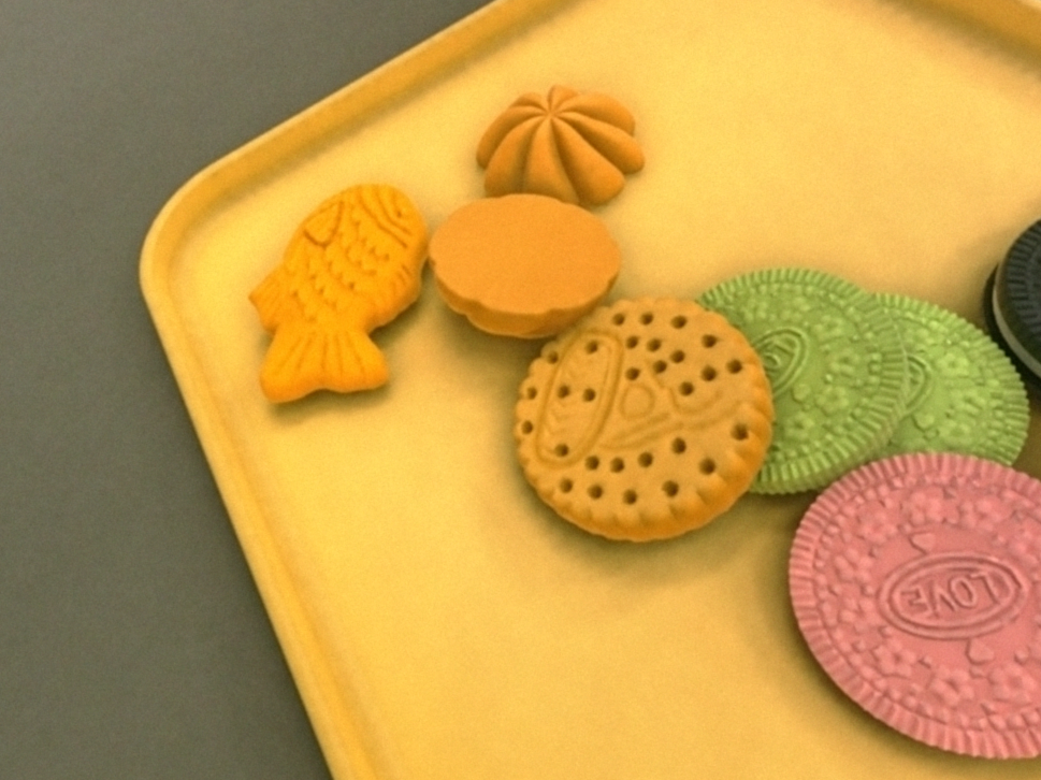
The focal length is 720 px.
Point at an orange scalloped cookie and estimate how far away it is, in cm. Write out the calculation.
Pixel: (577, 136)
Edges: (482, 136), (643, 152)
Apparent span = sqrt((643 - 482)**2 + (152 - 136)**2) = 162 px
True span ~ 4.3 cm
Distance from the camera = focal length * true span / apparent span = 720 * 4.3 / 162 = 19.1 cm
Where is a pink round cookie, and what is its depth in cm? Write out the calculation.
Pixel: (904, 596)
Edges: (945, 453), (945, 749)
Apparent span = 749 - 453 = 296 px
True span ~ 4.4 cm
Distance from the camera = focal length * true span / apparent span = 720 * 4.4 / 296 = 10.7 cm
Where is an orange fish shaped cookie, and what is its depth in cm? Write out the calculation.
Pixel: (334, 261)
Edges: (250, 302), (420, 279)
Apparent span = sqrt((420 - 250)**2 + (302 - 279)**2) = 172 px
True span ~ 4.3 cm
Distance from the camera = focal length * true span / apparent span = 720 * 4.3 / 172 = 18.0 cm
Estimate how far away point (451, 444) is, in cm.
16.0
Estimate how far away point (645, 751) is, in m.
0.12
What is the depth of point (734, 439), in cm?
12.1
